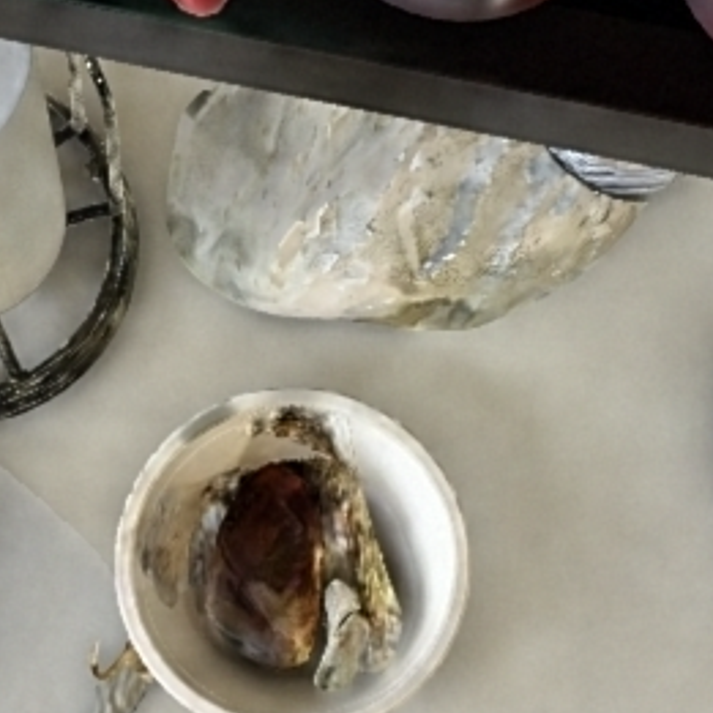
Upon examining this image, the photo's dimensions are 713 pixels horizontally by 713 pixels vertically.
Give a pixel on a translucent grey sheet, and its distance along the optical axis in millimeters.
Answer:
(39, 708), 1417 millimeters

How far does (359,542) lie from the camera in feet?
4.632

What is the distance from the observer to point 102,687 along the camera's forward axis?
1417 mm

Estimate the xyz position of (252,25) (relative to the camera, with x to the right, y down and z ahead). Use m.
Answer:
(-0.027, -0.085, 0.805)

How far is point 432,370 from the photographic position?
1.454 metres

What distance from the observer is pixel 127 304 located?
144.8 centimetres

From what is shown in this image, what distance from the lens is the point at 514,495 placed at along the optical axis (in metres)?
1.445

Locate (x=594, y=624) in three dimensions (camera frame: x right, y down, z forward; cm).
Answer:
(10.8, 12.2, 143.6)

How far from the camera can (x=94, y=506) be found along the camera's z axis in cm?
143.6

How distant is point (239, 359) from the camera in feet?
4.761

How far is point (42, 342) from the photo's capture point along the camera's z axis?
1.449m
